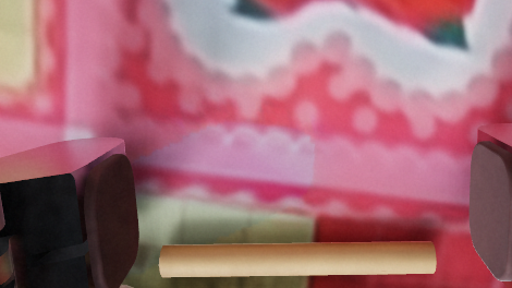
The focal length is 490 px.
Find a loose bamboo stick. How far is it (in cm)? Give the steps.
Pixel: (299, 260)
Edge pixels: (159, 261), (435, 257)
Span in pixels = sqrt((435 - 159)^2 + (261 - 257)^2) = 276 px
Physical span: about 8.2 cm
Distance from the camera = focal length * physical span / span in pixels = 490 * 8.2 / 276 = 14.6 cm
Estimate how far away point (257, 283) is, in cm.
15.8
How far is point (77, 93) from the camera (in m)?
0.145
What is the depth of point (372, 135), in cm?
14.8
